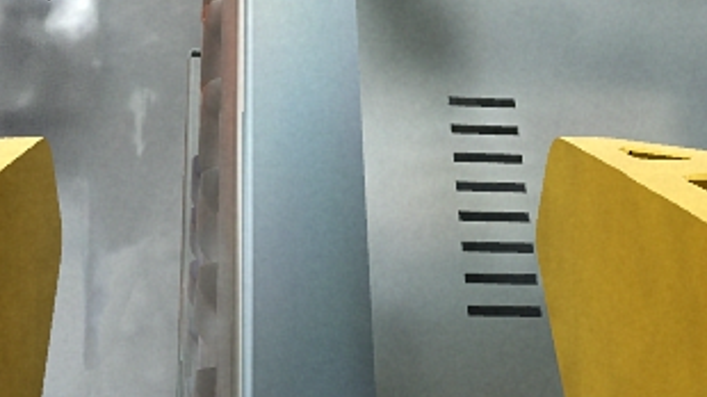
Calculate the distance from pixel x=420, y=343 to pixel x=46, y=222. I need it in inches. Around 4.1 in.
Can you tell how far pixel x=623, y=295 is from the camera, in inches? Somewhere near 3.1 in.
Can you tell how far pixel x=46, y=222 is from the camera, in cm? Approximately 9.2 cm.
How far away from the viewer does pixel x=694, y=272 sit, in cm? Depth: 6.5 cm.
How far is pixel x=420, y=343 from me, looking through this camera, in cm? Around 18.4 cm.
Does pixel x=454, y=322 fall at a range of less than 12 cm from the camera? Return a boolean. false
